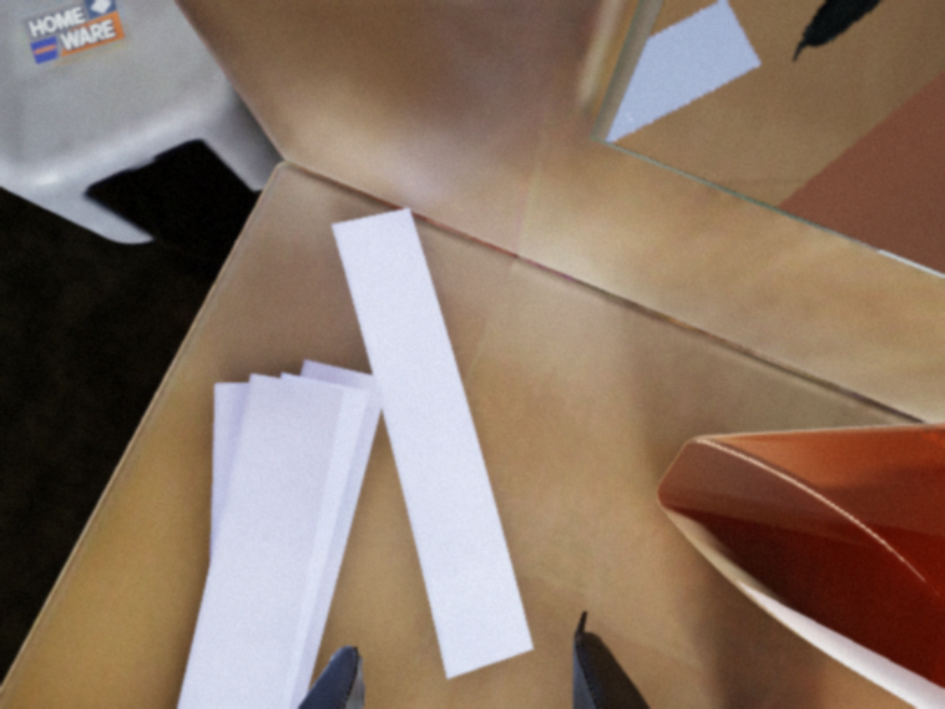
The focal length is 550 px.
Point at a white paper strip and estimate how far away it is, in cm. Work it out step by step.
Position in the image: (448, 553)
Edge pixels: (376, 215), (490, 663)
Apparent size = √((490 - 376)² + (663 - 215)²) = 462 px
Physical size ≈ 10.1 cm
Depth = focal length × physical size / apparent size = 550 × 10.1 / 462 = 12.0 cm
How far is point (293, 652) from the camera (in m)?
0.112
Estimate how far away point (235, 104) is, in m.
0.644
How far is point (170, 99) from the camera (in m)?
0.611
